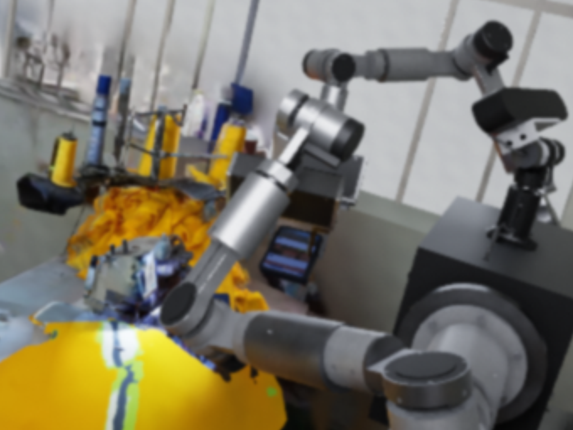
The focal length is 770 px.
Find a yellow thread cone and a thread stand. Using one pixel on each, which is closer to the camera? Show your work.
Yellow thread cone: pixel (64, 152), depth ≈ 160.0 cm
Thread stand: pixel (115, 174), depth ≈ 177.5 cm
Compare the depths: 160.0 < 177.5
Closer: yellow thread cone
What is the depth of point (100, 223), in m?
1.815
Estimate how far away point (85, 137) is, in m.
2.309
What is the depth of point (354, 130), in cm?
89.8
